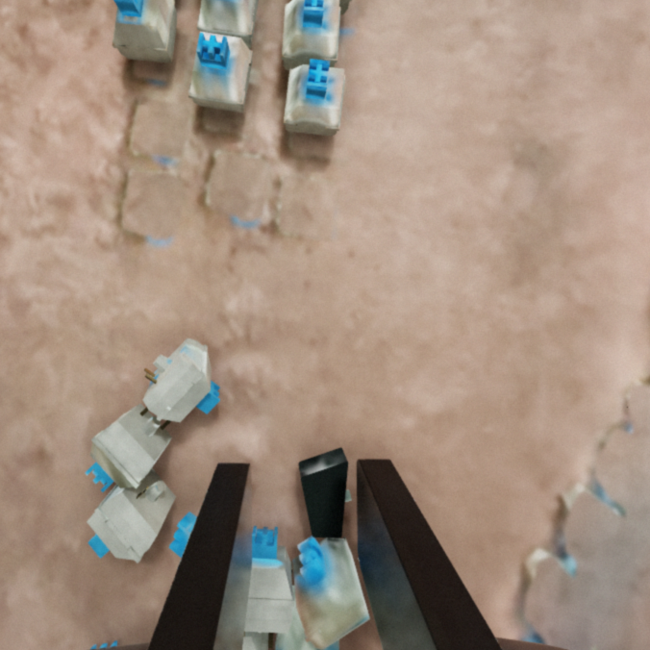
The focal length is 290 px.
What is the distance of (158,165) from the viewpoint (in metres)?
0.067

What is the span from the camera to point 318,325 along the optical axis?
81 millimetres

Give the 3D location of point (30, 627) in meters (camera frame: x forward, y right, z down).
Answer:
(0.083, -0.080, 0.078)

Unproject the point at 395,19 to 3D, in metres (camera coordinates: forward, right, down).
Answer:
(0.071, 0.020, -0.089)

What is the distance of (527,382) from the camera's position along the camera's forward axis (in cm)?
9.2

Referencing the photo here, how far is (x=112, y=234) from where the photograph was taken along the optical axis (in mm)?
69

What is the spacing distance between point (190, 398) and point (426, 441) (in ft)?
0.208

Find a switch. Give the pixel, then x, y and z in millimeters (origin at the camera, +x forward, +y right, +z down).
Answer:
(189,376), at (64, -31, 10)

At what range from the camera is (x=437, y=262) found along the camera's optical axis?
0.084 m

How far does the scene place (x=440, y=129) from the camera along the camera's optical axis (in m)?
0.078

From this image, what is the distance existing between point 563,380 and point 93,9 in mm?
169

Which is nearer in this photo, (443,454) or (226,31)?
(226,31)

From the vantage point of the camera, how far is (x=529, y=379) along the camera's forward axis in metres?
0.092

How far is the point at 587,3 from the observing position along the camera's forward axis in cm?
7.8

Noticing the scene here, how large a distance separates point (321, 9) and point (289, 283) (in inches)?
2.58

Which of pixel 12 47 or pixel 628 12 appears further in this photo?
pixel 628 12

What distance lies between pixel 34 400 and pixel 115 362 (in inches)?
0.97
